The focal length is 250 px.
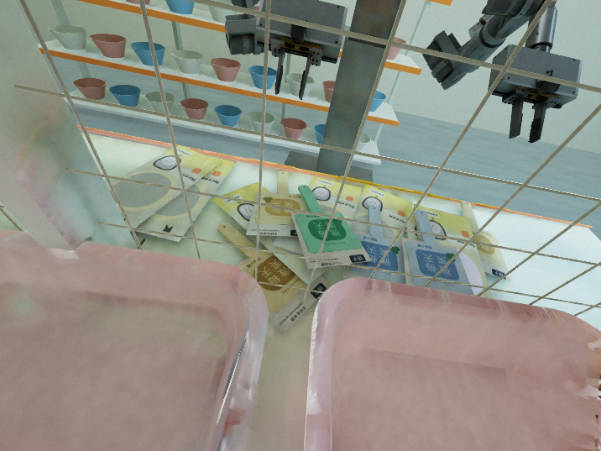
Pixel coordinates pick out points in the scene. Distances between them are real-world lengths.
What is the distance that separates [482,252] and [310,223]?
1.042ft

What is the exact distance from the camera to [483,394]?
284 mm

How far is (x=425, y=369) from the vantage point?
294 mm

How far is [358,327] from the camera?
28.5cm

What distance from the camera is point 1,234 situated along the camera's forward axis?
0.24 meters

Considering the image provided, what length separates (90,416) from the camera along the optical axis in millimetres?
224

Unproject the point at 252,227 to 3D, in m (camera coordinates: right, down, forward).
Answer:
(-0.075, 0.004, 0.396)

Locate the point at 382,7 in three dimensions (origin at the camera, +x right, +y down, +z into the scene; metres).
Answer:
(0.253, -0.667, 0.797)

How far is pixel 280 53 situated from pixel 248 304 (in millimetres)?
482

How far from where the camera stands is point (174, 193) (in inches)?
16.93

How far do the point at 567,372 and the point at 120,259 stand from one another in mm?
486

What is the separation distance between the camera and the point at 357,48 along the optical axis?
871 mm

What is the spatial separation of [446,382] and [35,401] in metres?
0.41

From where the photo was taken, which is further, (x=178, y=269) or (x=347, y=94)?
(x=347, y=94)

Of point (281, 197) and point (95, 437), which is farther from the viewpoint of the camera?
point (281, 197)

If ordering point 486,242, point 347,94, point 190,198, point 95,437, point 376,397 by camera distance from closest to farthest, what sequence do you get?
1. point 95,437
2. point 376,397
3. point 190,198
4. point 486,242
5. point 347,94

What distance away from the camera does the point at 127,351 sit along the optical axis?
26.4 cm
